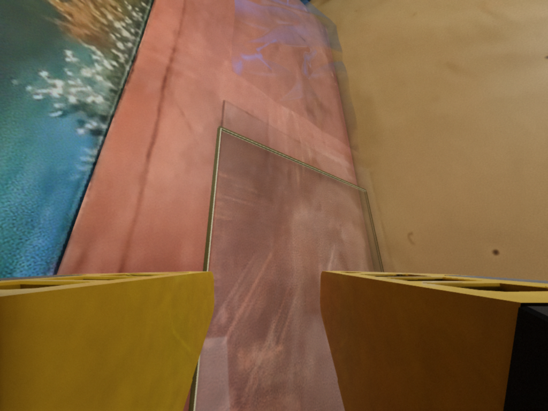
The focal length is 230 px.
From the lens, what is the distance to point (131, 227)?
0.113 m

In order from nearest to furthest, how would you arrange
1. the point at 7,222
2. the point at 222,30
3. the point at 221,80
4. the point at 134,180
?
the point at 7,222 → the point at 134,180 → the point at 221,80 → the point at 222,30

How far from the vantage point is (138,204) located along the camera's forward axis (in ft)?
0.391

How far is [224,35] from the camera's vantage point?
215mm

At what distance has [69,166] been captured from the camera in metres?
0.110

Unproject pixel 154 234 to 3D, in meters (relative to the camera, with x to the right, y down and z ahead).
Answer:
(-0.063, 0.015, 0.119)

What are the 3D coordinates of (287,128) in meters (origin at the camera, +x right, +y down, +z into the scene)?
(0.013, -0.077, 0.226)

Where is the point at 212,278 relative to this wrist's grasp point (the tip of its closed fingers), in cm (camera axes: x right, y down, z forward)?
(-1.8, -0.4, -0.1)

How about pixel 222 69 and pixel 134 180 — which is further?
pixel 222 69

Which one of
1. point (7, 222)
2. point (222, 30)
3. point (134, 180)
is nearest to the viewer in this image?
point (7, 222)

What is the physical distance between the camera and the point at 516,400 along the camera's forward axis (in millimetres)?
17

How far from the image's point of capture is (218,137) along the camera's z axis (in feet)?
0.540

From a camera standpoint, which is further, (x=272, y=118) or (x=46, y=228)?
(x=272, y=118)

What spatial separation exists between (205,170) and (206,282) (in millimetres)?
97

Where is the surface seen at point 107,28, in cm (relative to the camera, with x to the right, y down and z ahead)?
(-10.6, -11.3, 14.4)

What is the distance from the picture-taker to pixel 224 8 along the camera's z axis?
230 millimetres

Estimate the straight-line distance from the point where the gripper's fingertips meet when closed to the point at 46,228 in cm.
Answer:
9.9

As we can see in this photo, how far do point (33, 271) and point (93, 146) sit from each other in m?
0.065

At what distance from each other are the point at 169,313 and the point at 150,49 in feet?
0.598

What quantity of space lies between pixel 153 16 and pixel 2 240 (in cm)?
17.6

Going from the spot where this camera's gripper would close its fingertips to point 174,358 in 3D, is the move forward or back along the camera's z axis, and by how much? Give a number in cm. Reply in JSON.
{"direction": "back", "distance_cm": 2.7}

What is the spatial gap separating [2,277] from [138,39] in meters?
0.165

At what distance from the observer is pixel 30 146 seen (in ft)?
0.326

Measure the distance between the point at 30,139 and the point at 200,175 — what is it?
7.7 centimetres

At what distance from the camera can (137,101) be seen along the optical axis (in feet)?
0.453

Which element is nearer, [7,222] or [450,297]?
[450,297]

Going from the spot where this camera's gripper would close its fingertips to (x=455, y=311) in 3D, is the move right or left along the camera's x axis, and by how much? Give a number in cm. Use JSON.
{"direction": "right", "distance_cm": 2.1}
